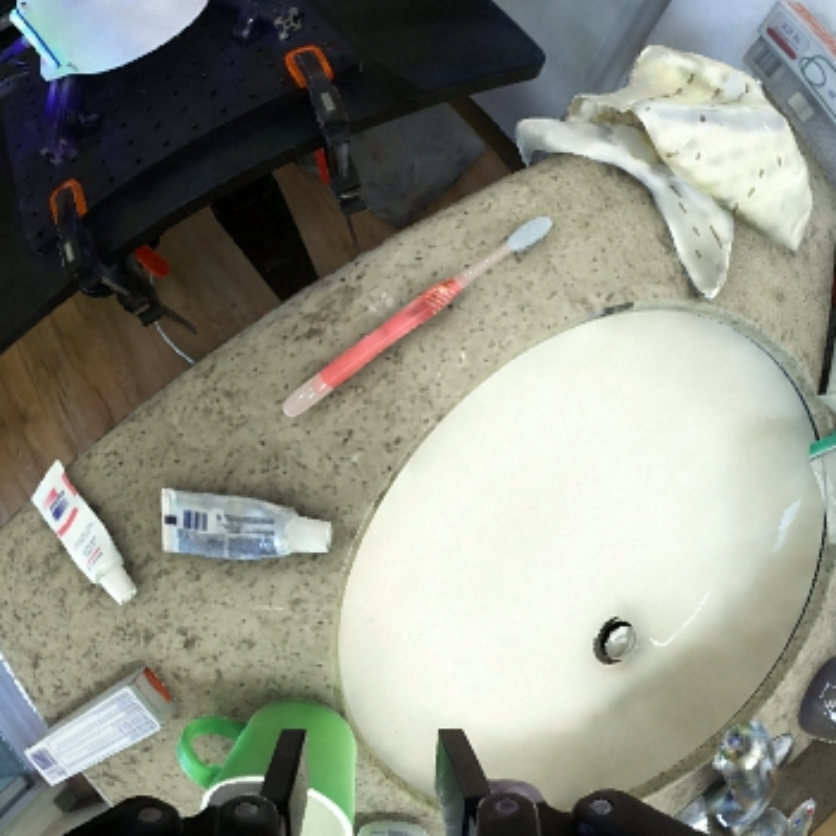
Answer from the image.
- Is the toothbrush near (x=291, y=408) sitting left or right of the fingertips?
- left
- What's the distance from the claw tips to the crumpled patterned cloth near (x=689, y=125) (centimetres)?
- 34.7 cm
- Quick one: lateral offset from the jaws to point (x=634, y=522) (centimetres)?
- 24.5 cm to the right
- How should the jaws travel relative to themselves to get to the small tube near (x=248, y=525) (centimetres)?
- 6.3 cm to the left, 5.9 cm up, 12.7 cm forward
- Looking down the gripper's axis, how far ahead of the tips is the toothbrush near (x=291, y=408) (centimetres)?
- 12.4 cm
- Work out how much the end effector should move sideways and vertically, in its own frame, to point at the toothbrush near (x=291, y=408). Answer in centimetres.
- 3.9 cm to the left, 12.1 cm up
